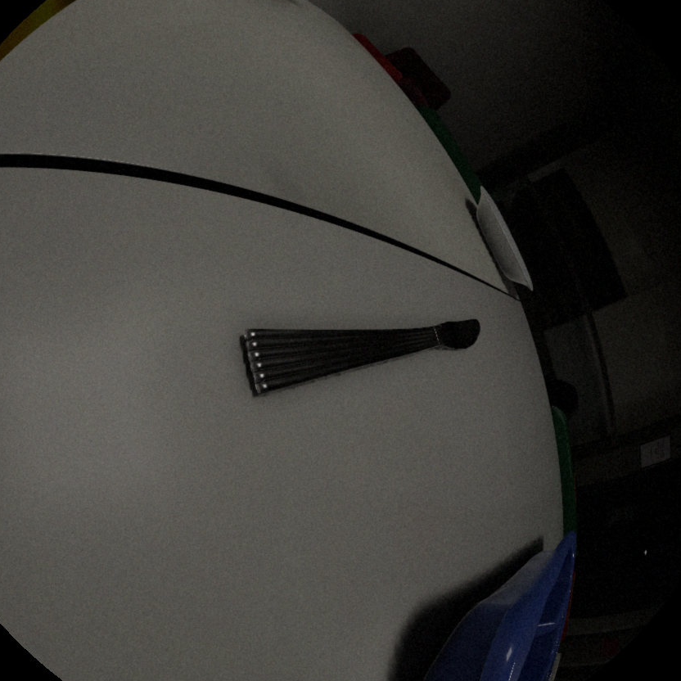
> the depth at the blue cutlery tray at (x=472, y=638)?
Approx. 3.1 in.
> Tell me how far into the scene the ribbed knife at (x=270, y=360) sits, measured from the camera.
Approx. 2.9 in.
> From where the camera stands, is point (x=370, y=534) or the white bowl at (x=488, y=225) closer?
Point (x=370, y=534).
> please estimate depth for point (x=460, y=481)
Approx. 5.4 in.
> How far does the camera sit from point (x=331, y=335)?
Approx. 3.7 in.
